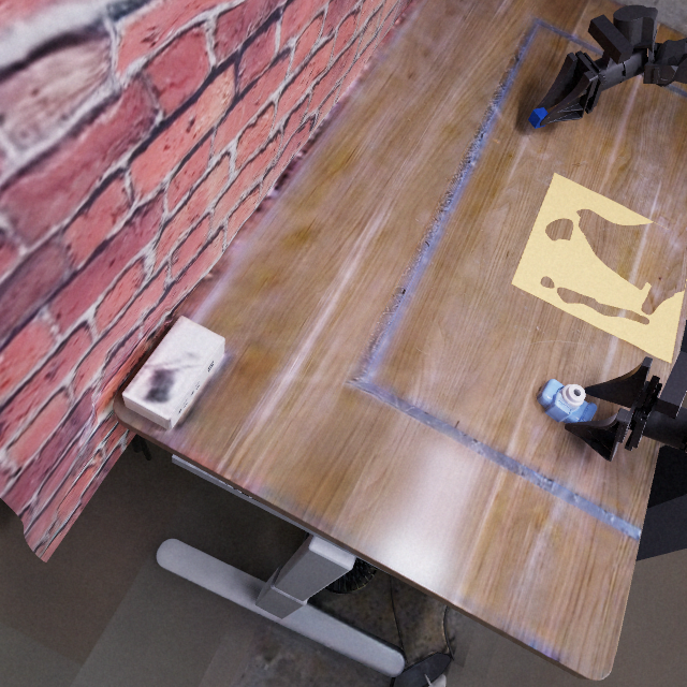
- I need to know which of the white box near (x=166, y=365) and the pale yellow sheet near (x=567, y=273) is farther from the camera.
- The pale yellow sheet.
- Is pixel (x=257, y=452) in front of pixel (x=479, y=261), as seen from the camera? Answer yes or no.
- Yes.
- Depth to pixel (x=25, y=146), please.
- 0.48 m.
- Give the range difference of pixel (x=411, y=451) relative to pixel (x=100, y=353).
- 0.15 m.
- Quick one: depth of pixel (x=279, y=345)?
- 0.95 m.
